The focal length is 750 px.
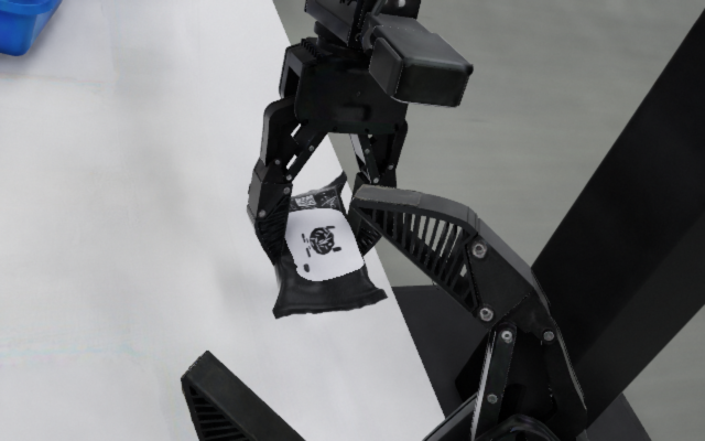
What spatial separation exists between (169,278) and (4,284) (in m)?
0.12

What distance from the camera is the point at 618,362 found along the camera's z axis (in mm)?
1012

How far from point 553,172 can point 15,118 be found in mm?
1896

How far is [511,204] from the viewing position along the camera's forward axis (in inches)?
84.72

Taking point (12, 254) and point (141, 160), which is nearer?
point (12, 254)

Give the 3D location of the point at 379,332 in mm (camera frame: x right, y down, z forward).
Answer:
(23, 95, 639)

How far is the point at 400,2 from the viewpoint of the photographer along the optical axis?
0.46 metres

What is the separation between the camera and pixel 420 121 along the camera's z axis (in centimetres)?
232.1

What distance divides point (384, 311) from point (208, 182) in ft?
0.68

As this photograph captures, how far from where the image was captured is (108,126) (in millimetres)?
723

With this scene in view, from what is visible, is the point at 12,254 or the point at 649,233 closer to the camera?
the point at 12,254

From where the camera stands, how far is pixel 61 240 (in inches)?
23.93

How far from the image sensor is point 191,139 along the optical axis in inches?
29.36

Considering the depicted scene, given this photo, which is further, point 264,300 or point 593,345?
point 593,345

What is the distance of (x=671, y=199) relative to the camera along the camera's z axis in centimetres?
82.0

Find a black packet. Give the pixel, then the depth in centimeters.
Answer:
(326, 271), 55.8 centimeters

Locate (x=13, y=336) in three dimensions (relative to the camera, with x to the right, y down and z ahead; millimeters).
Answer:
(-241, 83, 534)

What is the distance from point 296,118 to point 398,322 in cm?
22.6
